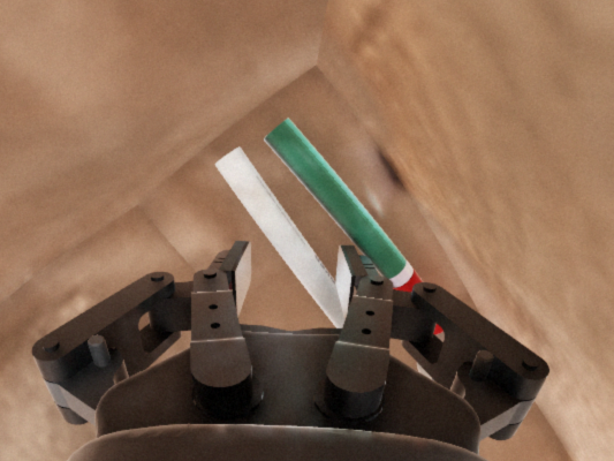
[request] What's the distance to the green marker near (301, 151) from the camera position? [mm] Number only.
[reply] 139
[request] How much farther into the scene does the white marker near (275, 217) lie than pixel (137, 141)? [mm] Number only.
[reply] 86
[request] Looking at this photo, what's the depth of pixel (99, 318)? [mm] Number only.
[reply] 79
[request] Say how far the white marker near (275, 217) is from the green marker near (301, 151). [mm] Number only.
[reply] 32
[request] Distance of pixel (452, 360) from the lens? [mm] Number only.
[reply] 89
[request] Let me check the distance from pixel (457, 274) to pixel (244, 212). [mm] Number only.
[reply] 125
